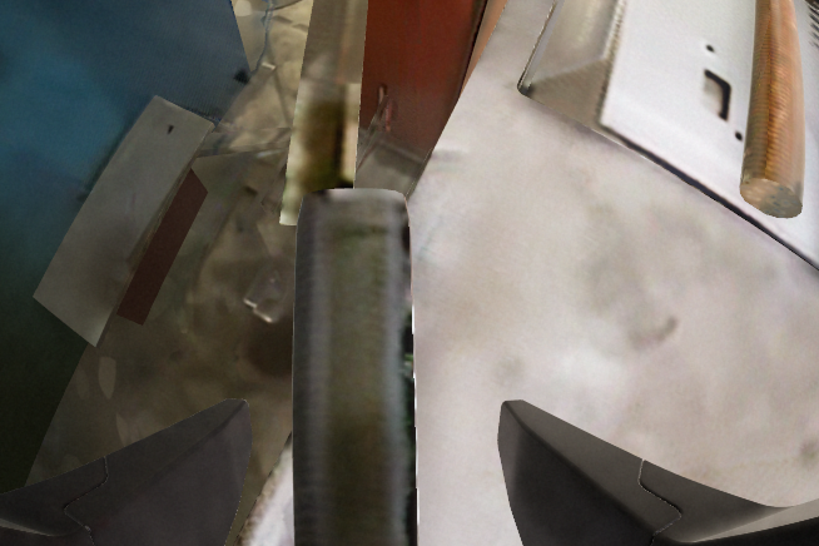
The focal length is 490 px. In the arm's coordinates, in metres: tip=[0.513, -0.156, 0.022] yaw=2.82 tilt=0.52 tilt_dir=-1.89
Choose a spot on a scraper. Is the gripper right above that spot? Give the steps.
Scraper: pixel (361, 371)
Going straight down, the gripper lands at: (375, 424)
Gap right in the image ≈ -0.003 m
Gap up in the image ≈ 0.013 m
Image right, in the arm's axes = (cos(yaw), sin(yaw)) = (cos(2.82), sin(2.82)) = (-0.949, 0.316)
Image up, in the arm's axes = (-sin(yaw), cos(yaw)) = (-0.316, -0.949)
Move = gap right × image right + gap up × image up = -0.003 × (-0.949, 0.316) + 0.013 × (-0.316, -0.949) = (-0.001, -0.013) m
Target = tip + move = (0.513, -0.156) + (-0.001, -0.013) = (0.512, -0.169) m
Distance to move = √((-0.001)² + (-0.013)²) = 0.013 m
Lined up (within 0.02 m)? 0.013 < 0.02, so yes
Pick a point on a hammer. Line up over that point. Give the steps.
Hammer: pixel (775, 80)
Going straight down, the gripper lands at: (375, 424)
Gap right in the image ≈ 0.160 m
Gap up in the image ≈ 0.114 m
Image right, in the arm's axes = (cos(yaw), sin(yaw)) = (cos(2.82), sin(2.82)) = (-0.949, 0.316)
Image up, in the arm's axes = (-sin(yaw), cos(yaw)) = (-0.316, -0.949)
Move = gap right × image right + gap up × image up = 0.160 × (-0.949, 0.316) + 0.114 × (-0.316, -0.949) = (-0.188, -0.058) m
Target = tip + move = (0.513, -0.156) + (-0.188, -0.058) = (0.325, -0.214) m
Distance to move = √((-0.188)² + (-0.058)²) = 0.197 m
Lined up already (within 0.02 m)? 0.197 ≥ 0.02, so no
